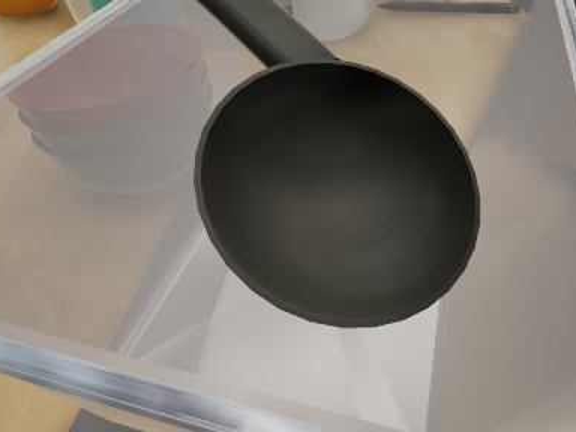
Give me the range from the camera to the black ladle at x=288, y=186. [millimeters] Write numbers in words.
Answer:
One hundred sixty-six millimetres.
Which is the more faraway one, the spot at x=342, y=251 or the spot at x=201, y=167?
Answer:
The spot at x=342, y=251.
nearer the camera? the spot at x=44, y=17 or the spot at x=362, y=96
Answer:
The spot at x=362, y=96.
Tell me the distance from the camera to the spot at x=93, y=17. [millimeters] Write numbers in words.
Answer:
One hundred seventy-one millimetres.
